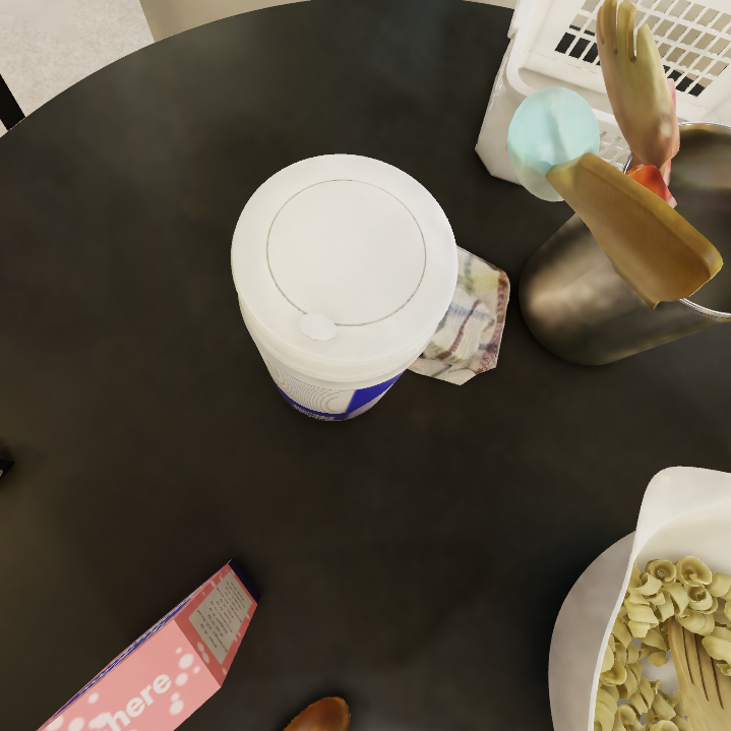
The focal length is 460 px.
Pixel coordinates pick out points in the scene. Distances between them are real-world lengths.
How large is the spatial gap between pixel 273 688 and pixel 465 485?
21.4 cm

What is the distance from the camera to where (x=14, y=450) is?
0.363 m

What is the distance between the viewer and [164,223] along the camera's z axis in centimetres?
42.1

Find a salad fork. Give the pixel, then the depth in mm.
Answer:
(628, 98), 249 mm

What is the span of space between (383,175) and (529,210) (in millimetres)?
302

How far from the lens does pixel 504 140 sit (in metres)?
0.424

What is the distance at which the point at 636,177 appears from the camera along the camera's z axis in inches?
10.09

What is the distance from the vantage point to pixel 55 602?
343mm

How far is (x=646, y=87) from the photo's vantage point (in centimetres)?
23.0

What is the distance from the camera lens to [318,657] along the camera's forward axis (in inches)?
13.94

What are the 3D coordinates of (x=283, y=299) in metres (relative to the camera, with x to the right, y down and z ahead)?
(-0.035, -0.028, 0.196)

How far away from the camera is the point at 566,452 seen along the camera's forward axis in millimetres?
413

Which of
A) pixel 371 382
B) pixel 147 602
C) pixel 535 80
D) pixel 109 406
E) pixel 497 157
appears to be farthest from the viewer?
pixel 535 80

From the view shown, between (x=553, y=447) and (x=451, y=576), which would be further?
(x=553, y=447)

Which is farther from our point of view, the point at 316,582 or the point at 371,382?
the point at 316,582

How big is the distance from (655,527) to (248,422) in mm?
293

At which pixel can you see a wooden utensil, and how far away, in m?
(592, 191), 0.213 m

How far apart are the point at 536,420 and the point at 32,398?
1.414ft

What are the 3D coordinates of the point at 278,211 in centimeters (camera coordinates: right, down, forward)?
(-4.0, -7.0, 20.7)
